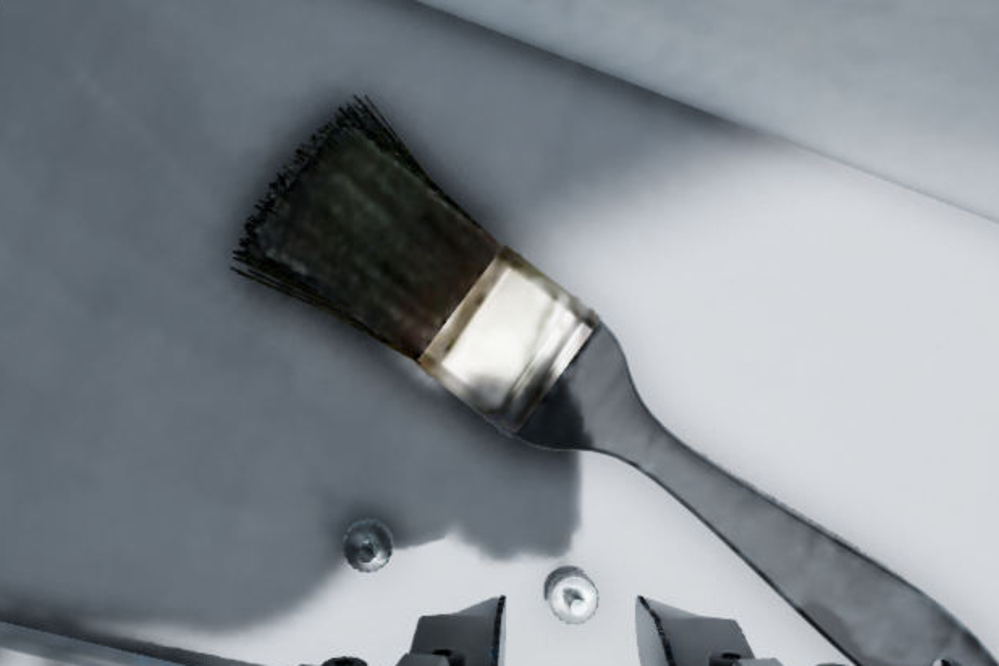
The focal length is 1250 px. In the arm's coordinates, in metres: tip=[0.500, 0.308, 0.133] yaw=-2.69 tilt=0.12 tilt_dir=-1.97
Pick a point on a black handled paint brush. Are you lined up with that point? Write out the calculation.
Black handled paint brush: at (492, 330)
Spot straight below the gripper: (543, 562)
Offset right in the picture ≈ -0.013 m
Offset up in the picture ≈ 0.052 m
Picture right, in the arm's axes = (cos(yaw), sin(yaw)) = (cos(-2.69), sin(-2.69)) = (-0.900, -0.436)
Picture up, in the arm's axes = (-sin(yaw), cos(yaw)) = (0.436, -0.900)
Move = offset right × picture right + offset up × picture up = -0.013 × (-0.900, -0.436) + 0.052 × (0.436, -0.900) = (0.034, -0.041) m
Goal = tip + move = (0.500, 0.308) + (0.034, -0.041) = (0.534, 0.267) m
Length of the move = √(0.034² + (-0.041)²) = 0.053 m
Lined up (within 0.02 m)? 0.053 ≥ 0.02, so no
